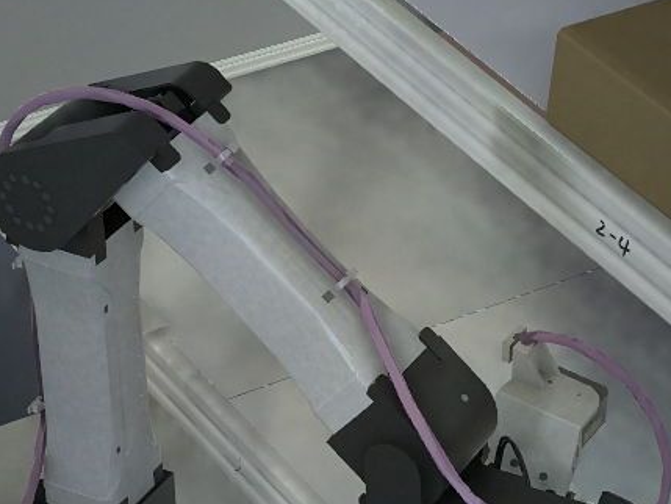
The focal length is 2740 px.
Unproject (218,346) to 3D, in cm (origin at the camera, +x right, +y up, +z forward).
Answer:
(-8.8, -7.1, 205.8)

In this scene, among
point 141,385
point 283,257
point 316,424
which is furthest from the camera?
point 316,424

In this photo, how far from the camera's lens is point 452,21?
1.636 meters

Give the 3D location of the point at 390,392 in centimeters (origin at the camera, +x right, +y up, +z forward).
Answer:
(3.0, -7.6, 147.8)

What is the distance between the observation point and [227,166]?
1.493m

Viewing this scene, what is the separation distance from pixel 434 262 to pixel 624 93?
0.700 metres

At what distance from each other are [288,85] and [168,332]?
0.373 m

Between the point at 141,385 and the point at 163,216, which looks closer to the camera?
the point at 163,216

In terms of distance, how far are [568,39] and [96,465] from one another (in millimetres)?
386

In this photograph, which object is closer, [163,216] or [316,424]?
[163,216]

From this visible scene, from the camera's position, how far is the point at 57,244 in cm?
152.9

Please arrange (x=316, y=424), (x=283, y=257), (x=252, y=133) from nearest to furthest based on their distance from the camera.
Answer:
(x=283, y=257) → (x=316, y=424) → (x=252, y=133)

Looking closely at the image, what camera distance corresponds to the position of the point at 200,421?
2.023 metres

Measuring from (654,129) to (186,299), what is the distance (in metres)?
0.706

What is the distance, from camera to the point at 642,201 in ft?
4.935

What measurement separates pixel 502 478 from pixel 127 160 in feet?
0.910

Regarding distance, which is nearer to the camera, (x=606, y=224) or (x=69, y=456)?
(x=606, y=224)

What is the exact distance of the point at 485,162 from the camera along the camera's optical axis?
1.604 metres

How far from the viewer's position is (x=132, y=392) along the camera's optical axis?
162.6 cm

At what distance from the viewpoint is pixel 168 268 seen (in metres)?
2.134

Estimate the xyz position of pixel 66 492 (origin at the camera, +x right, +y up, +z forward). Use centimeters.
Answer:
(-16.2, -14.5, 165.1)

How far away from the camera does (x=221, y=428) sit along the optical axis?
6.553ft

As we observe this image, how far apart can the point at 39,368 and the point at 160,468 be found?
102mm
